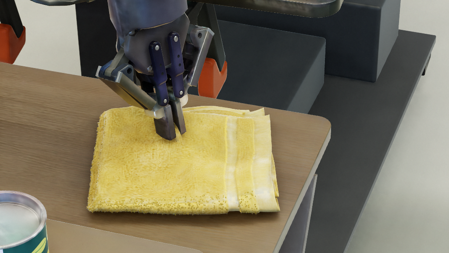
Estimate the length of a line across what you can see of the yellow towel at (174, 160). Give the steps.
Physical size ≈ 18.4 cm
Edge pixels: (92, 160), (274, 160)
Size in pixels = 274 − 92 = 182 px
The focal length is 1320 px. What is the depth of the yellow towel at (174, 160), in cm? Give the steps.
Depth = focal length × physical size / size in pixels = 1320 × 18.4 / 182 = 133.5 cm
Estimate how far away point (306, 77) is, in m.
2.316
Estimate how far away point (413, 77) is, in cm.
248.5
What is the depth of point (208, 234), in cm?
122.5
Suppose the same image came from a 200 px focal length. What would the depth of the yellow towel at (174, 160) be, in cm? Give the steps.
Depth = focal length × physical size / size in pixels = 200 × 18.4 / 182 = 20.2 cm
